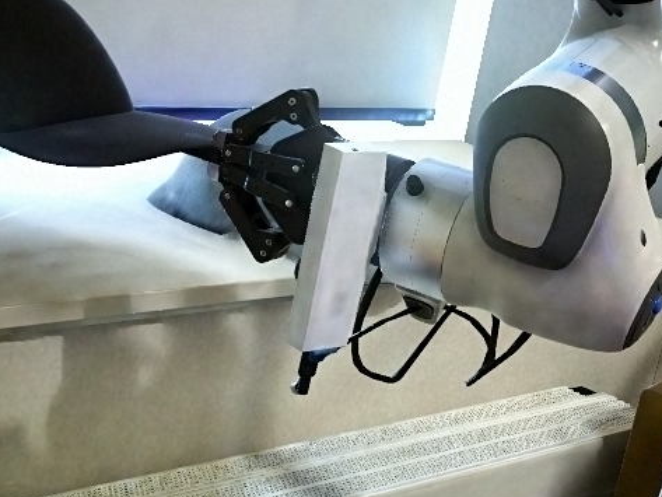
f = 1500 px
how far away is point (447, 220) from the camera in this shot
[cm] Round it. Number only. Answer: 94
Depth to the dark cap at (0, 69), please. [cm] Round it. Number only. Answer: 106
Is point (319, 94) more distant from the camera than 400 centimeters? (yes/no) Answer: no
